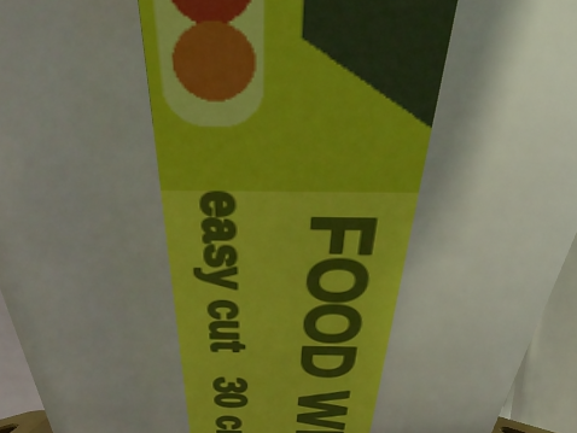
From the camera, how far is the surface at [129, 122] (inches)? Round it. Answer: 2 inches
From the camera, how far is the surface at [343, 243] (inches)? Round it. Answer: 2 inches
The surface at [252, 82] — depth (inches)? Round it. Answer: 2 inches
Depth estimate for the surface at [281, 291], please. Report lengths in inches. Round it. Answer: 2 inches
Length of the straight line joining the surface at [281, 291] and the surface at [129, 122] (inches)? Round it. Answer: 1 inch
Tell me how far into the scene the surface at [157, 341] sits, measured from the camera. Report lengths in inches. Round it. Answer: 2 inches
